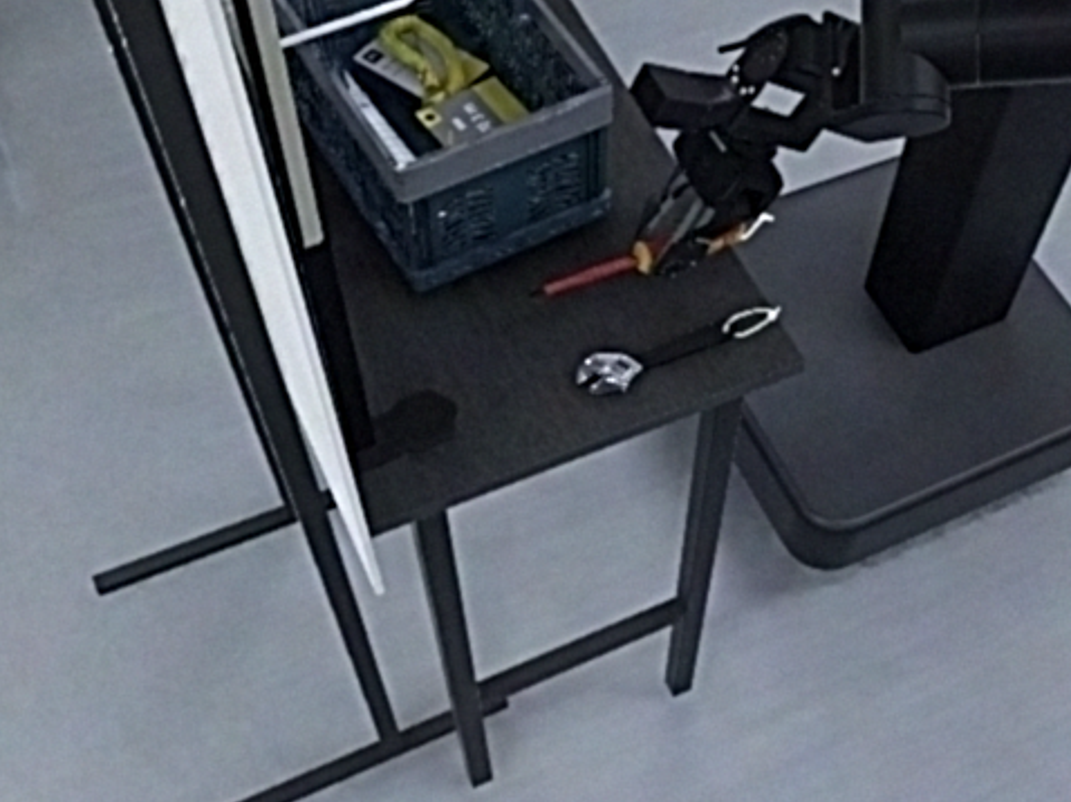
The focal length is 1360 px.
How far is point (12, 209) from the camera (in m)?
2.26
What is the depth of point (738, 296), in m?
1.22
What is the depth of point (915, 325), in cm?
195.7
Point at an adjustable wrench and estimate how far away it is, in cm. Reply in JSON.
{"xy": [615, 381], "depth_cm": 114.4}
